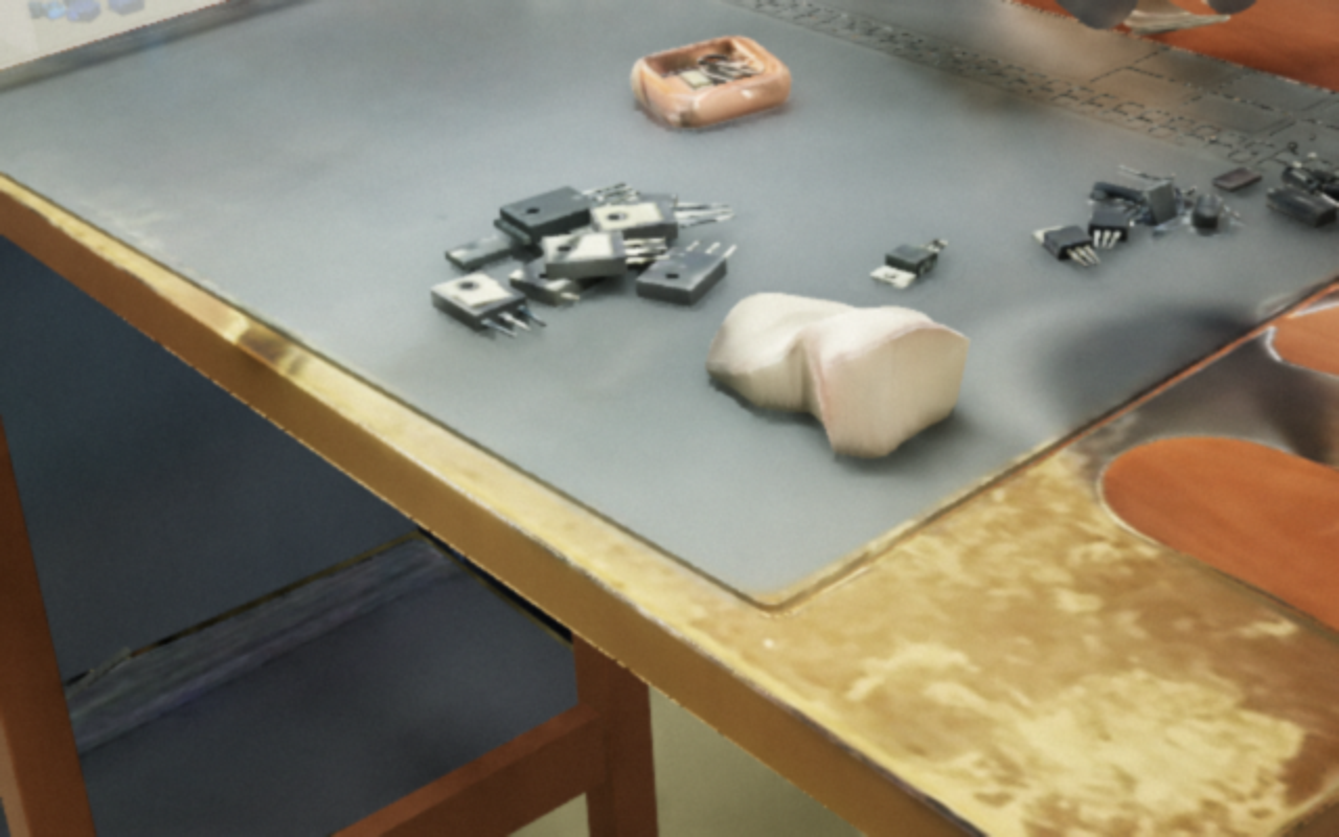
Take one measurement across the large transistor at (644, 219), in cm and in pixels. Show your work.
Actual size ~ 3.7 cm
Edge pixels: (589, 219), (730, 219)
Apparent size = 730 - 589 = 141 px
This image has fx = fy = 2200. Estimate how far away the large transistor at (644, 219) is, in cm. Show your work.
Depth = focal length * actual size / apparent size = 2200 * 3.7 / 141 = 57.7 cm
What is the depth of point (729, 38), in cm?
68.2
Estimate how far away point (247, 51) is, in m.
0.733
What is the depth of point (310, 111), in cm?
68.2
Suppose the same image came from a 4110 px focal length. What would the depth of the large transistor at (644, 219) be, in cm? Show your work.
Depth = focal length * actual size / apparent size = 4110 * 3.7 / 141 = 107.9 cm
